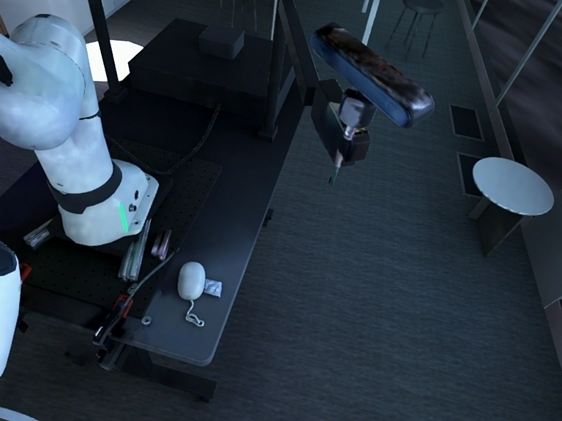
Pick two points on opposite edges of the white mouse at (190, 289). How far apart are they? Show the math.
Real span ≈ 12.5 cm
Edge pixels: (190, 321), (191, 261)
Apparent span = √((191 − 190)² + (321 − 261)²) = 60 px
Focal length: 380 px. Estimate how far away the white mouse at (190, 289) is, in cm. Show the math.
Depth = focal length × real span / apparent span = 380 × 12.5 / 60 = 79.2 cm
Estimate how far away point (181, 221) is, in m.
0.89
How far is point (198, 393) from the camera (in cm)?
138.3
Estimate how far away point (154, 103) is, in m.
1.19
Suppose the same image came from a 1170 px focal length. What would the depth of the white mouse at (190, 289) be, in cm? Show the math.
Depth = focal length × real span / apparent span = 1170 × 12.5 / 60 = 243.8 cm
